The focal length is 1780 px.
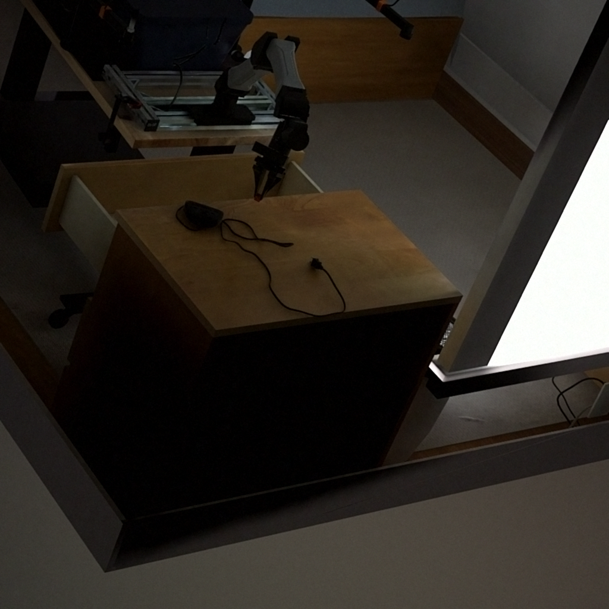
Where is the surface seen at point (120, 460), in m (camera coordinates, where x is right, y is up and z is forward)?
(-0.467, -0.395, 4.512)

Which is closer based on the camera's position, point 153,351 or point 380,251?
point 153,351

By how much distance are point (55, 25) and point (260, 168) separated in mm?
1040

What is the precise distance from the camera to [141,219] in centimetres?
441.1

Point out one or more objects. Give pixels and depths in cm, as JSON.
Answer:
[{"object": "black power cord", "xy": [316, 263], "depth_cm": 448.2}]

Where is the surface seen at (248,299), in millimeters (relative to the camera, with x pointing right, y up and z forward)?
(-134, 12, 4285)

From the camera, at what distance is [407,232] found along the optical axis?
21.083ft

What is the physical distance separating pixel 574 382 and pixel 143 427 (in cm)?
203.5

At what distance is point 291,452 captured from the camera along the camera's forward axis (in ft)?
15.284

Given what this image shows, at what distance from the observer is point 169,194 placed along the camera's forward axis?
4860 mm

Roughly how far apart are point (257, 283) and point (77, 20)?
114.0cm

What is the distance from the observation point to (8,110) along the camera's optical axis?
568.8 centimetres

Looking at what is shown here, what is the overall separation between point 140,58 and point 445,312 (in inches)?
45.99

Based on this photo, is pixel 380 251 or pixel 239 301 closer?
pixel 239 301

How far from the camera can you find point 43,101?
580.7cm

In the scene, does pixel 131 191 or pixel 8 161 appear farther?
pixel 8 161

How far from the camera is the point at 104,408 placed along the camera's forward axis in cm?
454.5

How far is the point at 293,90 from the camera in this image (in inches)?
176.83
